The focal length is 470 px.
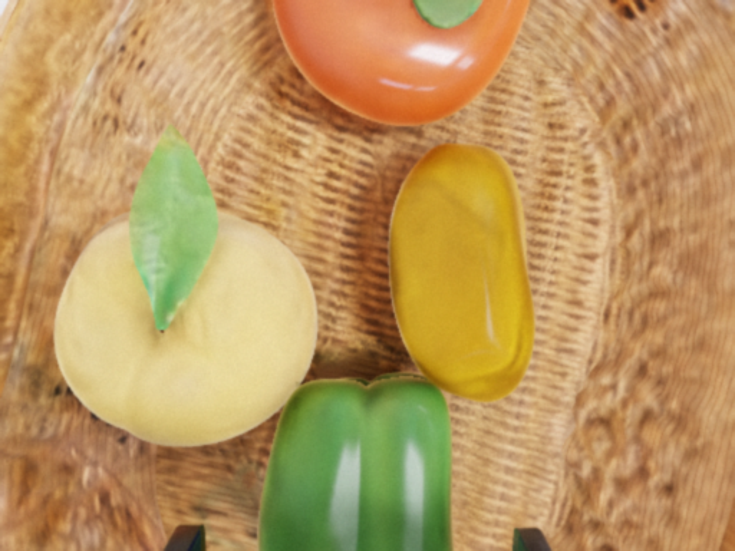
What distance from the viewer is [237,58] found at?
200 millimetres

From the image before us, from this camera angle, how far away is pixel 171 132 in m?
0.12

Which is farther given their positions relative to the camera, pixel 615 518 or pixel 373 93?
pixel 615 518

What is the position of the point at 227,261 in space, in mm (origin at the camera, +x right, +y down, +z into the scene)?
(-40, -4, 136)

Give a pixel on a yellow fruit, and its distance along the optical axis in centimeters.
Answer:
[193, 316], 13.5 centimeters

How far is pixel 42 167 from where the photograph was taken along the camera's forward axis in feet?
0.51

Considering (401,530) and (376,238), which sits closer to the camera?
(401,530)

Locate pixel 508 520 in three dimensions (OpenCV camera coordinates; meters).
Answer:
(0.059, 0.102, 0.197)

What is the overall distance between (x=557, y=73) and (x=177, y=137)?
0.16 metres

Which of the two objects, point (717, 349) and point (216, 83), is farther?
point (216, 83)

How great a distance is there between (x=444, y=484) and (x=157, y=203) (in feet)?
0.38

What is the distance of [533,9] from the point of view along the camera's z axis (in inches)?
7.78

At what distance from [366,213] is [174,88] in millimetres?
94

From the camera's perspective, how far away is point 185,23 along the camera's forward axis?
18.6 centimetres

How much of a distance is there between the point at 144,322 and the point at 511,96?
16.7 centimetres

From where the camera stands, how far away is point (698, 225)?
0.18 metres

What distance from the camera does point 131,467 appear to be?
0.20 meters

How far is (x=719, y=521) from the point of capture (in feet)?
0.51
